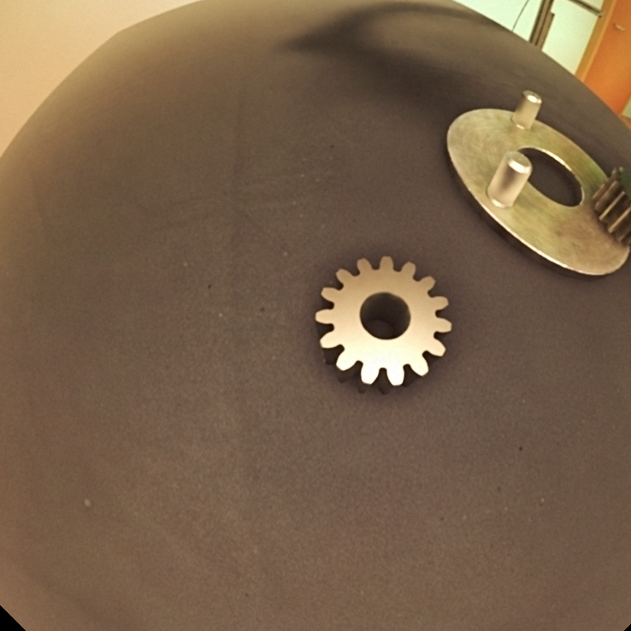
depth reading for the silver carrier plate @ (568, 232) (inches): 5
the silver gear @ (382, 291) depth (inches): 4
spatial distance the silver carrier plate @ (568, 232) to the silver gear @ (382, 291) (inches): 5
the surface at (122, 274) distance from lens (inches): 5
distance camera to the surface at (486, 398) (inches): 4
